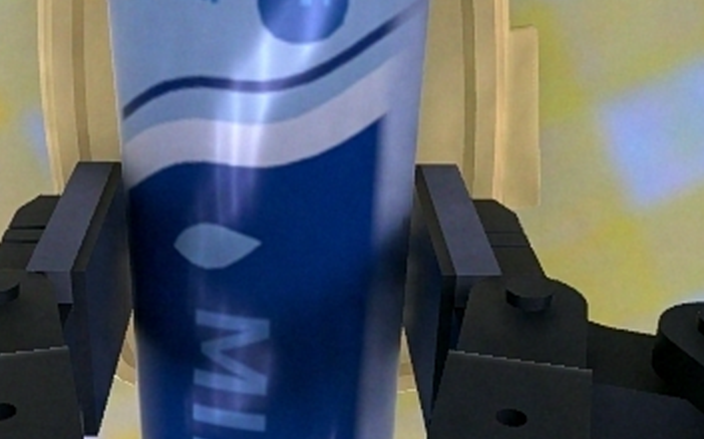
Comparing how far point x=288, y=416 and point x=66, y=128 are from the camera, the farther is point x=66, y=128.
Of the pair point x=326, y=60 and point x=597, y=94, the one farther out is point x=597, y=94.
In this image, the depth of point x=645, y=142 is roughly 24.6 centimeters.
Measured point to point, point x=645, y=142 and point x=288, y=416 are 13.3 centimeters apart.
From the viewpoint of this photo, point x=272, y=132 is 13.1 centimeters away.
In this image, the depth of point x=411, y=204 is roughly 14.4 centimeters.
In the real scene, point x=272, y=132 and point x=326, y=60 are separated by 1.0 centimeters, point to point.
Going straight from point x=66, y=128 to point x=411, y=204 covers 5.7 centimeters.
